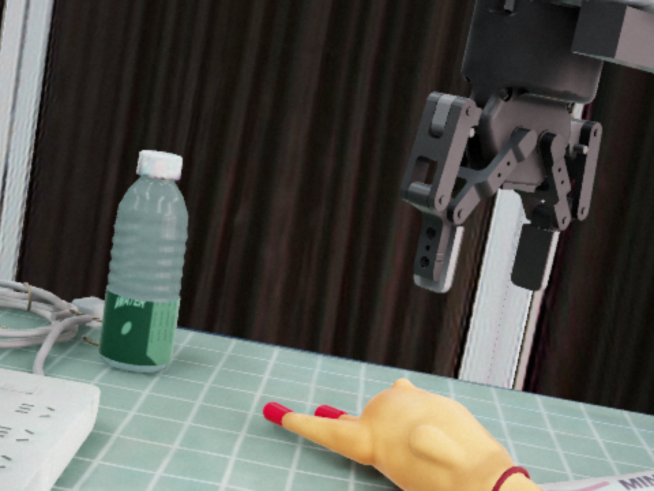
Input: How far is the yellow rubber chicken @ x=462, y=449 away from the power strip cable @ x=47, y=347?
1. 0.344 metres
2. 0.724 metres
3. 0.164 metres
4. 1.523 metres
Output: 1
Input: How far from the camera would you say the yellow rubber chicken @ x=462, y=449 is?
1. 1.188 metres
2. 0.371 metres
3. 0.663 metres
Output: 3
Input: Which one's further back, the surface at x=142, y=18 or the clear plastic bottle @ x=142, y=333?
1. the surface at x=142, y=18
2. the clear plastic bottle @ x=142, y=333
Output: 1
Input: How far away does the power strip cable @ x=47, y=347 sit from the point where this was shot?
1. 1.794 metres
2. 1.228 metres
3. 0.841 metres
Output: 3
